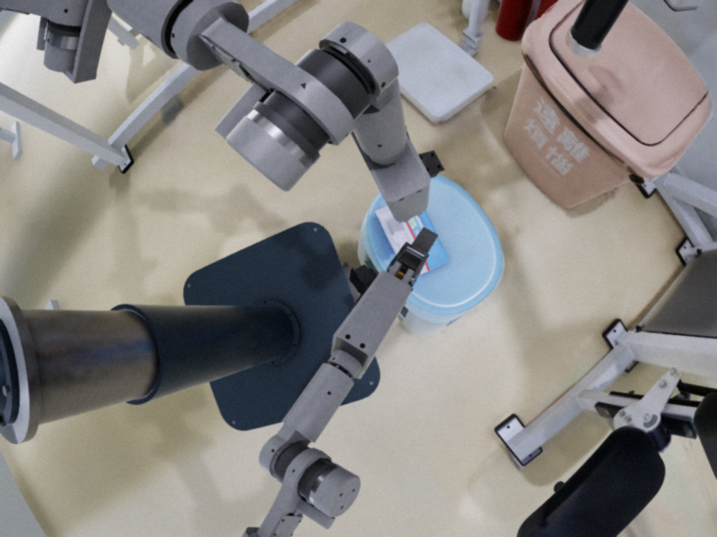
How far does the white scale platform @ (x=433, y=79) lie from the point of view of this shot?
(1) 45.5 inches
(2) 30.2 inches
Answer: 1
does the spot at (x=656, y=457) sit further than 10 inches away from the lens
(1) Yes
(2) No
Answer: 1
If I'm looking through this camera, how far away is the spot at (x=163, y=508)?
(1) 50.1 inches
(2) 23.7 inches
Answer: 1
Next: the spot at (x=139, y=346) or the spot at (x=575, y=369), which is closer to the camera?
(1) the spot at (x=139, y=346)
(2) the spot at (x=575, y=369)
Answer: 1
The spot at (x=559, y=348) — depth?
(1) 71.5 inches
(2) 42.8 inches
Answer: 2
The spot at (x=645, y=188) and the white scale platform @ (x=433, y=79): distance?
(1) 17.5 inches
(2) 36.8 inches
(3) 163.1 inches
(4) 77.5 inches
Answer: 2
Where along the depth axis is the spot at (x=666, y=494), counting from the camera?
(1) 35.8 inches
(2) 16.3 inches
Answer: 1
